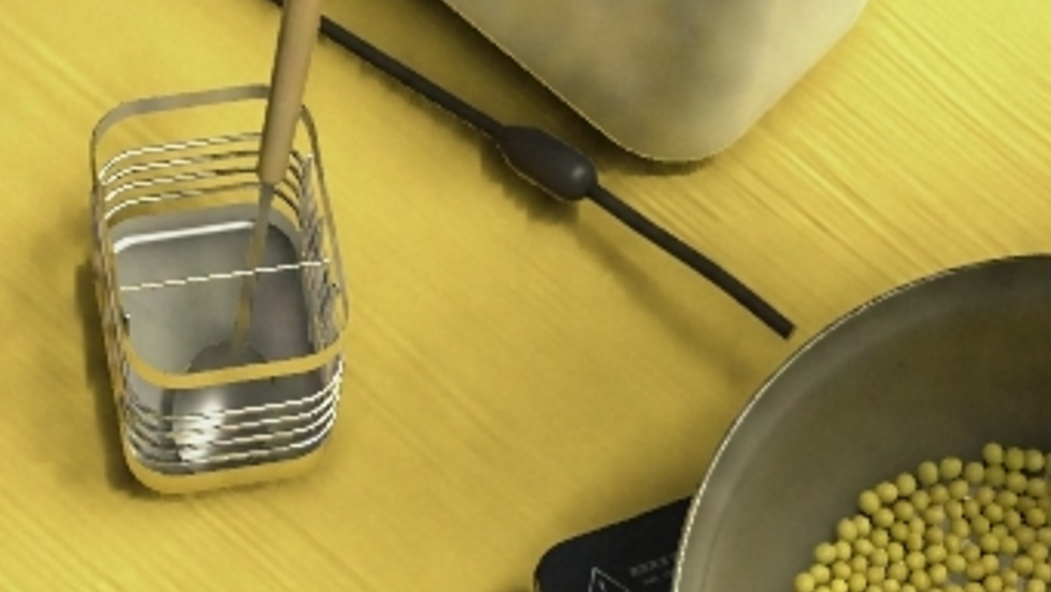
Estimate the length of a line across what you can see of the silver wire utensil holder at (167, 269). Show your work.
Actual size: about 13.3 cm
Edges: (189, 93), (254, 483)
Apparent size = sqrt((254 - 189)^2 + (483 - 93)^2) = 395 px
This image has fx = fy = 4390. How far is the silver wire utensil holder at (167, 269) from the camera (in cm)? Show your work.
Distance = focal length * actual size / apparent size = 4390 * 13.3 / 395 = 147.8 cm
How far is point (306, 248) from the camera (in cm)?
147.3
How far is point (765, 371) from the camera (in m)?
1.504
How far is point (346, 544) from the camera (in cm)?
146.4
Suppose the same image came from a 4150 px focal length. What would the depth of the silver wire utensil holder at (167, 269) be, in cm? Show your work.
Distance = focal length * actual size / apparent size = 4150 * 13.3 / 395 = 139.7 cm
